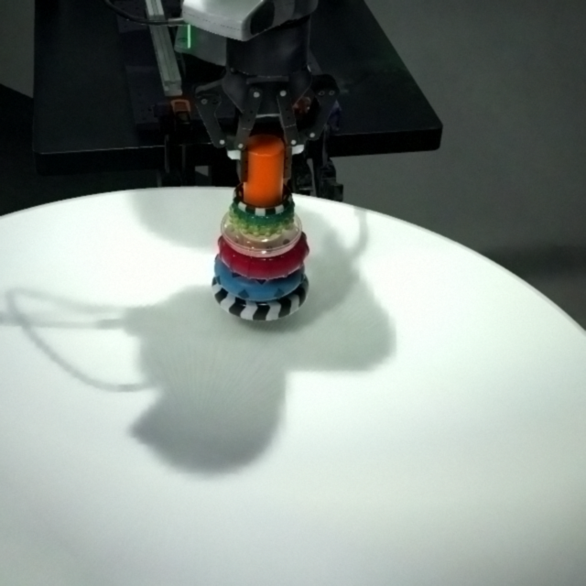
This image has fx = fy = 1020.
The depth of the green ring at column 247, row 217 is 101.5 cm.
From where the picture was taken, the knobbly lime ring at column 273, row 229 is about 102.3 cm away.
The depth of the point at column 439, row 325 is 111.9 cm.
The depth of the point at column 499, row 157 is 267.0 cm.
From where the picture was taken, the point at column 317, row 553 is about 86.8 cm away.
